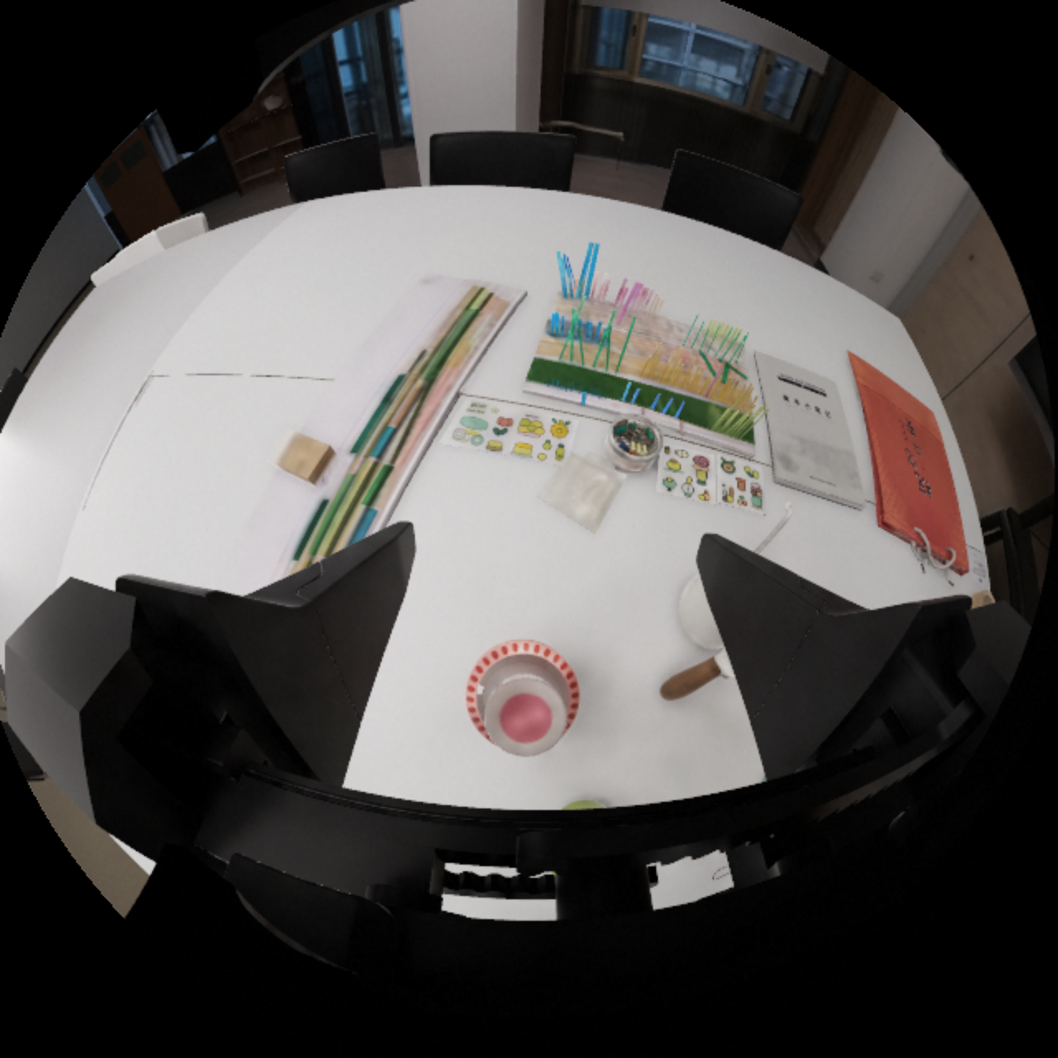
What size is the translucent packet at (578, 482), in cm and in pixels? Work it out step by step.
Physical size ≈ 6.8 cm
Opposite edges: (558, 469), (611, 503)
Apparent size = √((611 - 558)² + (503 - 469)²) = 63 px
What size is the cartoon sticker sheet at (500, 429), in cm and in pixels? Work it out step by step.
Physical size ≈ 14.2 cm
Opposite edges: (451, 420), (571, 443)
Apparent size = √((571 - 451)² + (443 - 420)²) = 122 px
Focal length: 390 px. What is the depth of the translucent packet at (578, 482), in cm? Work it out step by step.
Distance = focal length · physical size / apparent size = 390 · 6.8 / 63 = 42.1 cm
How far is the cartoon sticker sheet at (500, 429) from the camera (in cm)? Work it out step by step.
Distance = focal length · physical size / apparent size = 390 · 14.2 / 122 = 45.4 cm
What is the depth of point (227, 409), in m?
0.451
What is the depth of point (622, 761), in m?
0.315
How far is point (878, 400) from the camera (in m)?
0.481
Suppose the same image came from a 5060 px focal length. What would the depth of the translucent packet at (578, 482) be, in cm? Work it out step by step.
Distance = focal length · physical size / apparent size = 5060 · 6.8 / 63 = 546.2 cm
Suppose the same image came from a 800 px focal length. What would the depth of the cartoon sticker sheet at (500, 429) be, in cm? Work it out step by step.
Distance = focal length · physical size / apparent size = 800 · 14.2 / 122 = 93.1 cm
